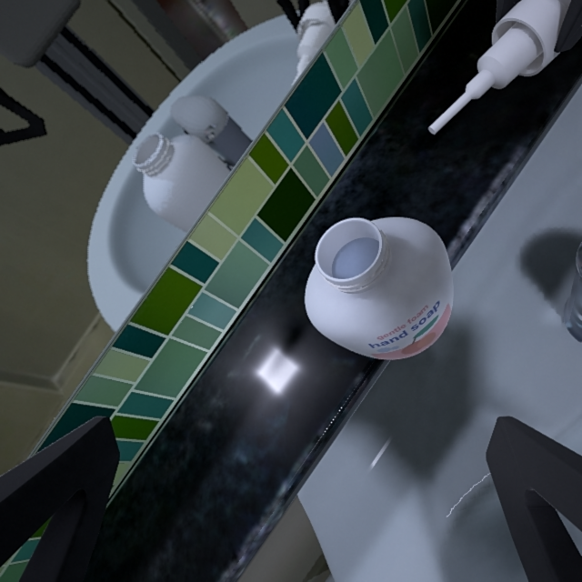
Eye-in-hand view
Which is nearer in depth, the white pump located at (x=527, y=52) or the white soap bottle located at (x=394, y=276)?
The white soap bottle
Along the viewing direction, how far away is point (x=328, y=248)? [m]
0.199m
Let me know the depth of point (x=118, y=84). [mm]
190mm
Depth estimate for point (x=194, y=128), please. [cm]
22.5cm
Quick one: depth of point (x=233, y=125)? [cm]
24.1cm
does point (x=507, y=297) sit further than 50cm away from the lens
No
